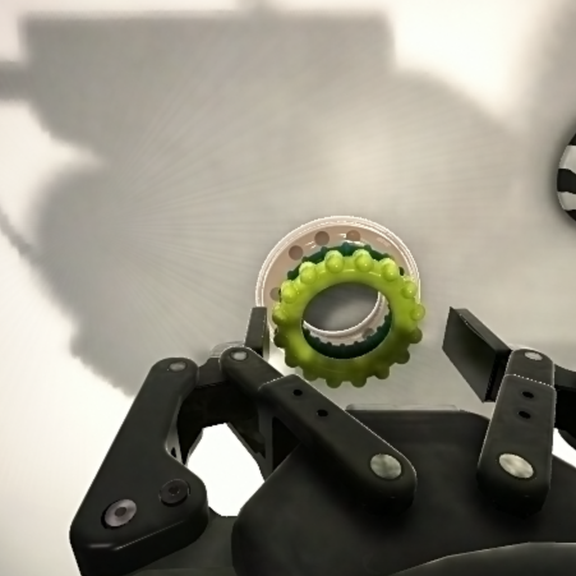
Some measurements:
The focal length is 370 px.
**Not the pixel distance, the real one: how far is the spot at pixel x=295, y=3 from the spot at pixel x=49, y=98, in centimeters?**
around 11.6 cm

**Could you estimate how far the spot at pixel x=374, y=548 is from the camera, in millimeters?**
around 63 mm

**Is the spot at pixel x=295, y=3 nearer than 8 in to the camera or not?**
yes

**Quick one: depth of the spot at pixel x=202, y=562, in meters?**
around 0.066 m

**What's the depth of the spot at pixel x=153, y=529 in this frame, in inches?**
around 2.5 in

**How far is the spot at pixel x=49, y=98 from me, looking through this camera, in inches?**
around 6.5 in

